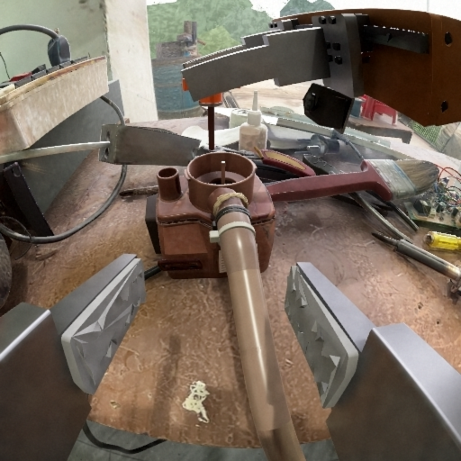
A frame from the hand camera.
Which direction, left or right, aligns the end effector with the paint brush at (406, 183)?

My answer: right.

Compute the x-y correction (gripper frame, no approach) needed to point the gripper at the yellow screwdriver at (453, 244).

It's 10.1 inches right and 1.1 inches down in the gripper's frame.

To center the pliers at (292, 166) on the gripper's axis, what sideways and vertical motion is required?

The sideways and vertical offset from the gripper's axis to the pliers at (292, 166) is 2.9 inches right and 1.6 inches up.

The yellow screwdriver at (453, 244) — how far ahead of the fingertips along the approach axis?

Still 4.2 inches.

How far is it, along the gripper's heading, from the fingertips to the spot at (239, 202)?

Close to 2.7 inches.

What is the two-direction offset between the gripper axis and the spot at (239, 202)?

To line the gripper up with the spot at (239, 202) in its own frame, it should move 0.4 inches right and 0.6 inches up.

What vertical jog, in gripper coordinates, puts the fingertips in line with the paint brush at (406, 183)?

The up/down offset of the paint brush at (406, 183) from the tool axis, in the tool frame, is 1.3 inches up.

